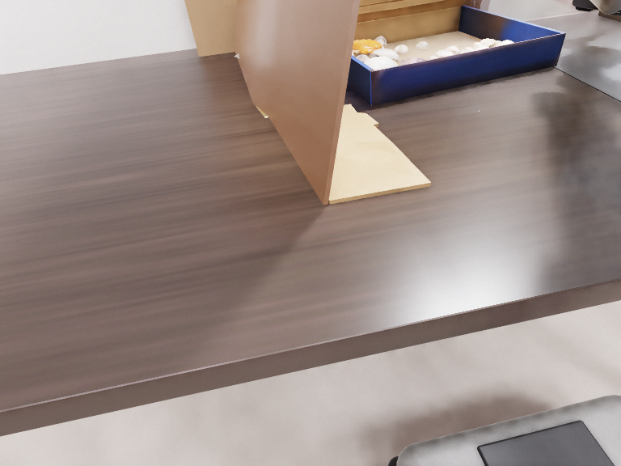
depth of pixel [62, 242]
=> Approximately 11.2 inches.
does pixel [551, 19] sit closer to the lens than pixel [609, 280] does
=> Nope
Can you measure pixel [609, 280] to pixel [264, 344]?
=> Around 8.1 inches.
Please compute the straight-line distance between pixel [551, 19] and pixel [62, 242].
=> About 31.6 inches, straight-line.
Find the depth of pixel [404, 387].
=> Somewhere near 36.8 inches.
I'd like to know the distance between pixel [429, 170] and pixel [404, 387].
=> ~30.4 inches
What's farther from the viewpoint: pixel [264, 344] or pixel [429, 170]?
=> Pixel [429, 170] sits farther back.
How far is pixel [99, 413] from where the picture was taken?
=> 8.0 inches.
